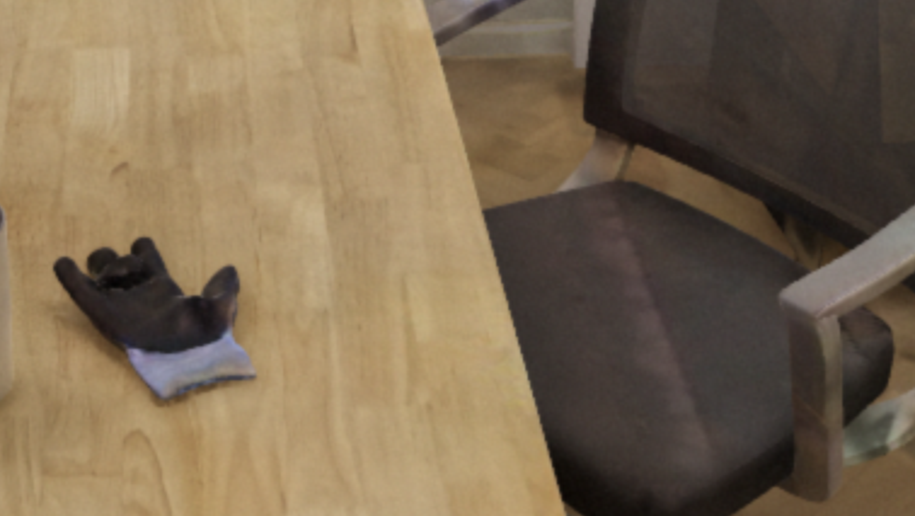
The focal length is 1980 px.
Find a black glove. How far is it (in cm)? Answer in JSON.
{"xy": [129, 304], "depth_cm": 138.8}
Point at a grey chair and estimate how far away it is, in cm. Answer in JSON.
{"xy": [763, 374], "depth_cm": 175.1}
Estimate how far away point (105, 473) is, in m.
1.259
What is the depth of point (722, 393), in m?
1.727
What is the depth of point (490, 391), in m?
1.329
